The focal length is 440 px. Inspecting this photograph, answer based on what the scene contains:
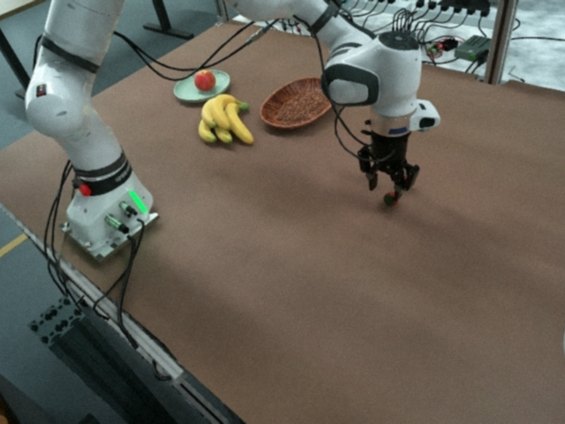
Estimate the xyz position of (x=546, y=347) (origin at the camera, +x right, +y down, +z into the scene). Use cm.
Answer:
(44.7, 23.0, 74.9)

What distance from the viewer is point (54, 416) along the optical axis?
158.8 centimetres

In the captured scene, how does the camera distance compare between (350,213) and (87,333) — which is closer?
(87,333)

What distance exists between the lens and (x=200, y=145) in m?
1.319

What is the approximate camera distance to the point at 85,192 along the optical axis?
3.215ft

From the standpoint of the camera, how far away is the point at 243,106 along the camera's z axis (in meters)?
1.392

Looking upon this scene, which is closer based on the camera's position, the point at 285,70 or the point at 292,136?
the point at 292,136

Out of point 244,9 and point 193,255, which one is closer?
point 244,9

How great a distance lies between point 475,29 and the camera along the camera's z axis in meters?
1.592

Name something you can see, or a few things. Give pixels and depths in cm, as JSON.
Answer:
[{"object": "brown wicker basket", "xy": [298, 104], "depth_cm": 139.0}]

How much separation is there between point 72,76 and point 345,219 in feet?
2.098

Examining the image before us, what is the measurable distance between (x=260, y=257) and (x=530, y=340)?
0.536 metres

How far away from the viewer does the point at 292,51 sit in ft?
5.468

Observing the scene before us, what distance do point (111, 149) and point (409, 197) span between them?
0.687 meters

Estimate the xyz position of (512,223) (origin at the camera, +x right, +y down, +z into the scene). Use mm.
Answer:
(492, 26, 943)

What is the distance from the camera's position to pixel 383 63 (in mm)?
757

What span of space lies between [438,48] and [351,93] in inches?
34.59

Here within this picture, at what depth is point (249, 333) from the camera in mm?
849
